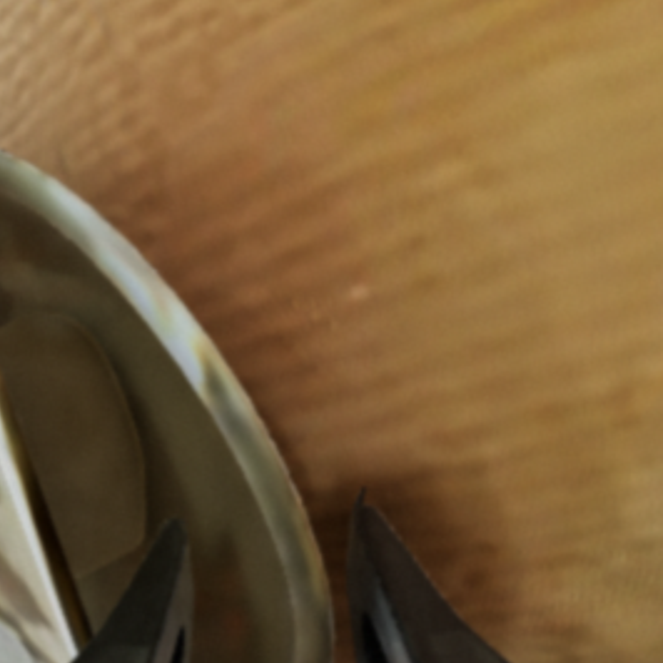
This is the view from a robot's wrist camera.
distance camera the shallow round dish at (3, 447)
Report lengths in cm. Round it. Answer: 6 cm
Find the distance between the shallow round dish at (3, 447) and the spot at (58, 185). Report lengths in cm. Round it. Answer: 4 cm
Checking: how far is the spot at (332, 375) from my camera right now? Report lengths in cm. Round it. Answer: 10 cm
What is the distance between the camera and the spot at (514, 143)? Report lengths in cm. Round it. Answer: 8 cm
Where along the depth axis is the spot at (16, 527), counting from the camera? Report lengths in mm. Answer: 71 mm
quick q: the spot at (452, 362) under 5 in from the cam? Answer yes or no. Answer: yes
